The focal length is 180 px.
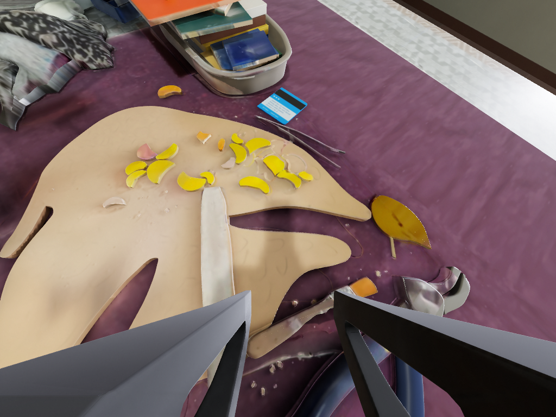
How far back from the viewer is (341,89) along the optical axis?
270 millimetres

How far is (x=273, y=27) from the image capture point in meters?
0.260

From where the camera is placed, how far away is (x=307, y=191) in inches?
7.58

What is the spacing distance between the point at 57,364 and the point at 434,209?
27.9cm

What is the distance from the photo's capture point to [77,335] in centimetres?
13.3

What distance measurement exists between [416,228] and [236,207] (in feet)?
0.633

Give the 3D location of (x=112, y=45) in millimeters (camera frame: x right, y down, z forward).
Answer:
(-253, -249, 267)

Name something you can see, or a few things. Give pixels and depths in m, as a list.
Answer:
- yellow slab [207, 45]: 0.229 m
- grey plastic tray [263, 80]: 0.238 m
- long flat whitish strip [218, 235]: 0.163 m

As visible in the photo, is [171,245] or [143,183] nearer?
[171,245]

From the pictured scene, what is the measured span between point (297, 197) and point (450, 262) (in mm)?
172

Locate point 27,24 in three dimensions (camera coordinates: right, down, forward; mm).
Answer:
(-284, -209, 198)

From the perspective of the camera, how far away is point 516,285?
7.05 inches

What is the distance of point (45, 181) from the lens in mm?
175

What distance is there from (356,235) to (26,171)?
13.92 inches

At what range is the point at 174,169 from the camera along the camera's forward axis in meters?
0.190

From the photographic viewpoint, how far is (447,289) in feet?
0.525

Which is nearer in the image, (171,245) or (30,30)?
(171,245)

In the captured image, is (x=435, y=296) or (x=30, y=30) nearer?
(x=435, y=296)
